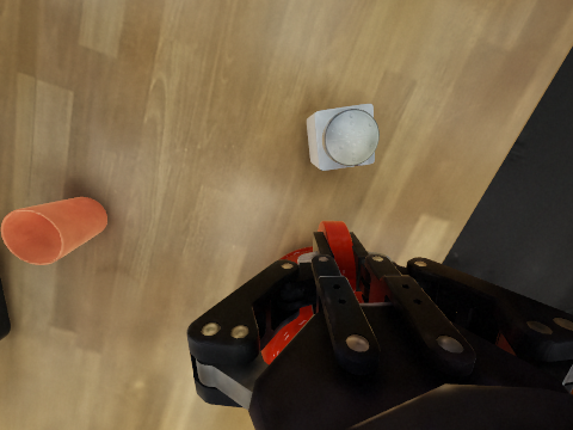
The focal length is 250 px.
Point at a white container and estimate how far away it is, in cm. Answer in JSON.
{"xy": [352, 141], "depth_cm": 13.6}
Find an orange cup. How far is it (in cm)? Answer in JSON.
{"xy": [47, 223], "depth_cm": 19.6}
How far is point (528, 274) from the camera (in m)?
1.071
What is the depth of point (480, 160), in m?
0.206
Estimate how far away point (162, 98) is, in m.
0.191
